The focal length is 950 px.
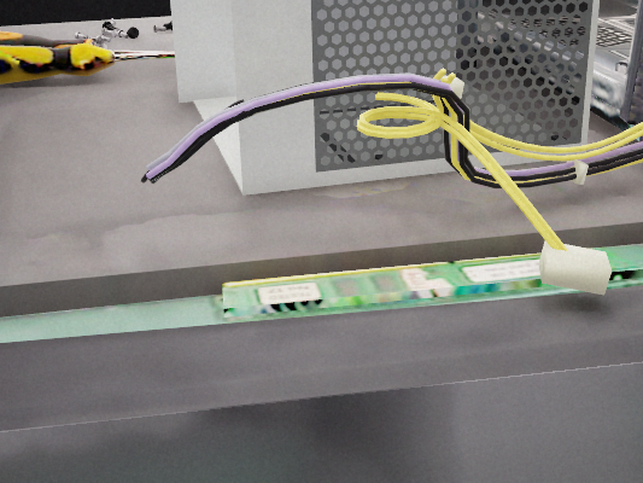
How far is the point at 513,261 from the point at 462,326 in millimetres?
49

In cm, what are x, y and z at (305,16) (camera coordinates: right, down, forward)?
(-0.6, -7.9, 33.4)

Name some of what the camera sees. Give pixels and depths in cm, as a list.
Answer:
- green ram stick (350, 283): 29.9 cm

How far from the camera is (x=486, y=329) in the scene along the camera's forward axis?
0.269 metres

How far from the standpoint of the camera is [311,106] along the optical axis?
34.7cm

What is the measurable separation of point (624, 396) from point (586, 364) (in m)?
0.016

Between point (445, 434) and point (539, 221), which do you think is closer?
point (445, 434)

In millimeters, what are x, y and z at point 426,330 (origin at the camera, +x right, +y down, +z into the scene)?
(30, 25, 270)

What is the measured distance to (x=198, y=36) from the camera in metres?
0.468

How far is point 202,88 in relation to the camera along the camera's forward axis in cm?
47.8

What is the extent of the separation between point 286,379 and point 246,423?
0.049ft

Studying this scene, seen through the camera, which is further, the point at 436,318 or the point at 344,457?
the point at 436,318

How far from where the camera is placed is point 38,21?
90.9cm

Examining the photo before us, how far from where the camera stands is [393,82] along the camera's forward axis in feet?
0.926

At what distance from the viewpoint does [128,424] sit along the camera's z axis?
0.236 metres

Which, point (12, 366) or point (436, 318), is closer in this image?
point (12, 366)

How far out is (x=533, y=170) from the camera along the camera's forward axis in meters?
0.331

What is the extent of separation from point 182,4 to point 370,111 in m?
0.194
